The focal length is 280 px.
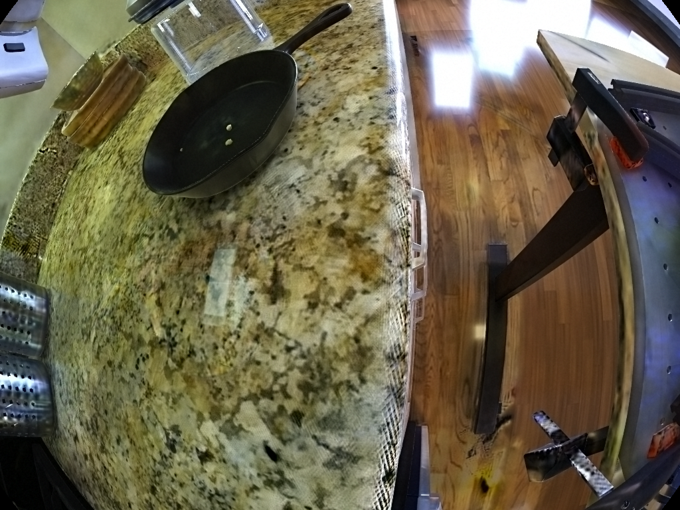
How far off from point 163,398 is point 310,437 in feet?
0.385

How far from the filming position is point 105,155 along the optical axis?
0.327 m

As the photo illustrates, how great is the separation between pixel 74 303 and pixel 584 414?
143.2cm

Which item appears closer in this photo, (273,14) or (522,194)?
(273,14)

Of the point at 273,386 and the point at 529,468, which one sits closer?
the point at 273,386

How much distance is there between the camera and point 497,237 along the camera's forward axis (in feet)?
3.249

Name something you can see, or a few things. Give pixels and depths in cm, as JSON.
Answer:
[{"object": "wooden plate", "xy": [85, 139], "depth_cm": 33.0}, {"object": "brown round wooden tableware", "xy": [78, 117], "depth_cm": 28.6}, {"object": "silver utensil holder", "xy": [45, 378], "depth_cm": 21.0}, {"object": "small black frying pan", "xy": [236, 113], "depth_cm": 22.2}]

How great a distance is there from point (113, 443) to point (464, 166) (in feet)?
4.423

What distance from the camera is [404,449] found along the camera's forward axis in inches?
22.89

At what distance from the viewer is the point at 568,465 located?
14.0 centimetres

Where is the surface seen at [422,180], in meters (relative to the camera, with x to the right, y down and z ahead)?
(0.354, -0.323, 1.159)

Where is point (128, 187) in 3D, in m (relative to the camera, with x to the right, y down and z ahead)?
(-0.244, -0.078, 0.257)

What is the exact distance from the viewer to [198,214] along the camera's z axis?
0.654 feet

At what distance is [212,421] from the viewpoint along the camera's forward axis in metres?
0.144

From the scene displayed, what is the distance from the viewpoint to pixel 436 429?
2.743 feet

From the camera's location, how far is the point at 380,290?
5.60 inches

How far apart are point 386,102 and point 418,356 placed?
0.932 m

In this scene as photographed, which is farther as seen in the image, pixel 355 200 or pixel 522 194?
pixel 522 194
